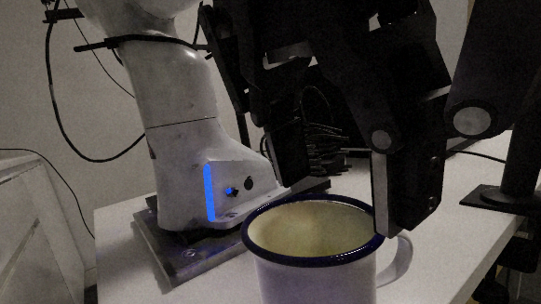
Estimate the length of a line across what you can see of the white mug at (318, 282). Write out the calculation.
Actual size ~ 10.6 cm
Edge pixels: (260, 299), (412, 257)
Size in the image = sqrt((412 - 260)**2 + (299 - 257)**2) = 158 px
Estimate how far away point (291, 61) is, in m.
0.109
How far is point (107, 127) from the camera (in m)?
1.517
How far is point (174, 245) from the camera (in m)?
0.301
